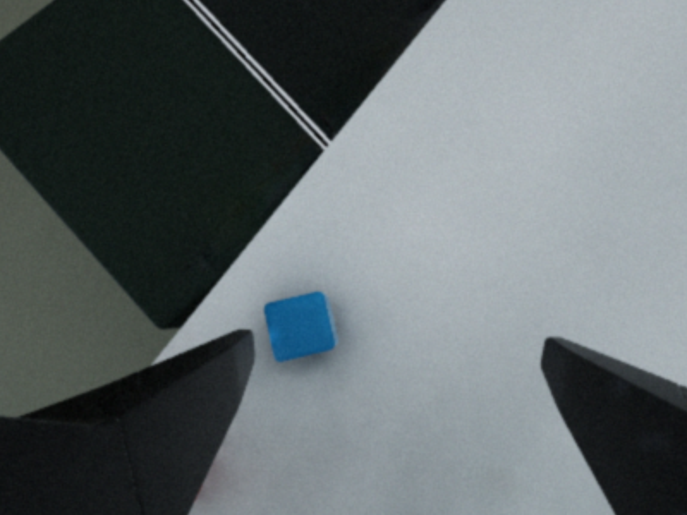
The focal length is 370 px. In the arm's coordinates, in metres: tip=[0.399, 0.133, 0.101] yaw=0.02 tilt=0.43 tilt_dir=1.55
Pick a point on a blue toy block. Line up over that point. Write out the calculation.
Blue toy block: at (297, 327)
Going straight down, the gripper lands at: (385, 336)
Gap right in the picture ~ -0.039 m
Gap up in the picture ~ 0.005 m
Picture right, in the arm's axes = (cos(yaw), sin(yaw)) = (cos(0.02), sin(0.02)) = (1.000, 0.020)
Picture up, in the arm's axes = (-sin(yaw), cos(yaw)) = (-0.020, 1.000)
Move = gap right * picture right + gap up * picture up = -0.039 * (1.000, 0.020) + 0.005 * (-0.020, 1.000) = (-0.039, 0.004) m
New position = tip + move = (0.399, 0.133) + (-0.039, 0.004) = (0.360, 0.137) m
Length of the move = sqrt((-0.039)**2 + 0.004**2) = 0.039 m
Lined up before moving (within 0.02 m)? 0.039 >= 0.02, so no
